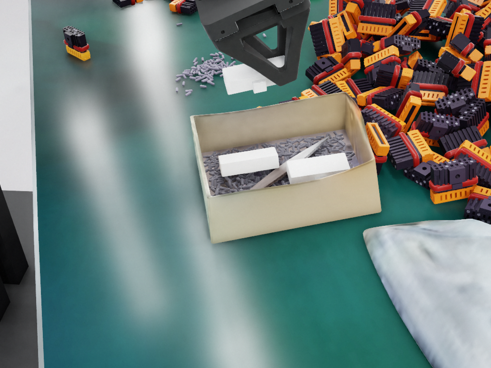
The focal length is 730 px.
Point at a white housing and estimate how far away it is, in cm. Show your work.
Location: (259, 163)
Edge pixels: (219, 166), (278, 157)
Size in the image = sqrt((278 - 219)^2 + (166 - 157)^2) = 60 px
Real size: about 4.8 cm
Depth = focal length * real size / size in the image = 730 * 4.8 / 60 = 58.4 cm
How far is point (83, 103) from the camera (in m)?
0.732
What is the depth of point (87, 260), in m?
0.549
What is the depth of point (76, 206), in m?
0.603
